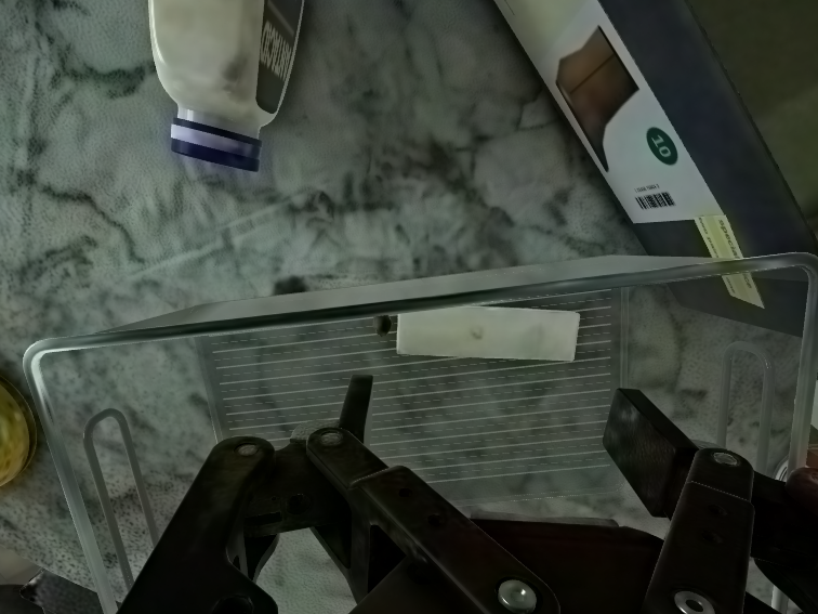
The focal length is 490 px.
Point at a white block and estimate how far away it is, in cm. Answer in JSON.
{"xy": [465, 339], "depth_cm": 26.0}
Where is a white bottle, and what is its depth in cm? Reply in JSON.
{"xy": [203, 50], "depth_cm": 18.5}
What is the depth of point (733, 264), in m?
0.143
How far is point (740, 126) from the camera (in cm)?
14.3
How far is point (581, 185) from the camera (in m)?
0.255
